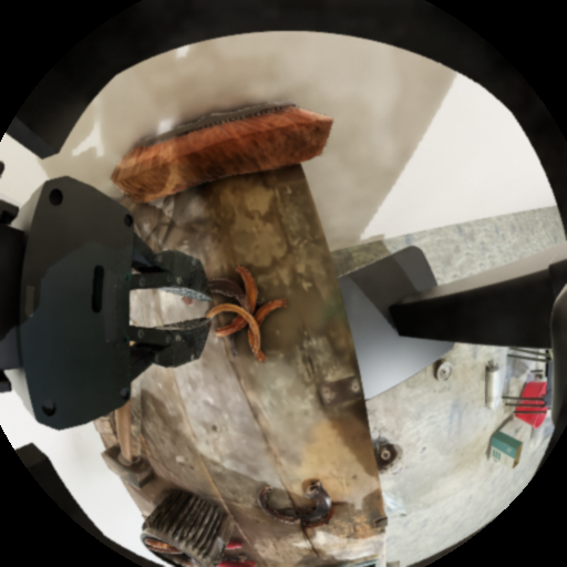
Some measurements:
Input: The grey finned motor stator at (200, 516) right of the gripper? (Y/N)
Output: N
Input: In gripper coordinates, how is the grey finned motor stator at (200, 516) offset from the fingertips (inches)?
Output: It's 2.1 inches to the left, 13.3 inches down and 0.5 inches forward.
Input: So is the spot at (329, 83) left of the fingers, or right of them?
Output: Hmm, right.
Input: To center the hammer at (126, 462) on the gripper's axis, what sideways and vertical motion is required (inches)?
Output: In the gripper's frame, pointing the fingers straight at the hammer at (126, 462) calls for a shift of 8.0 inches to the left and 11.2 inches down.
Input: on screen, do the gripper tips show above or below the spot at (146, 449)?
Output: The gripper tips appear above the spot at (146, 449) in the picture.
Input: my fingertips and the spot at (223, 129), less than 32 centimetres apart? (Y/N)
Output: Y
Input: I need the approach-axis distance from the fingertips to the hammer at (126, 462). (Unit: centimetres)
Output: Close to 3.0 centimetres.
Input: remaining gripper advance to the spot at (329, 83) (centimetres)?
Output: 2.3 centimetres forward.
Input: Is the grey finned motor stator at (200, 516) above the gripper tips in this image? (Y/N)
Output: N.
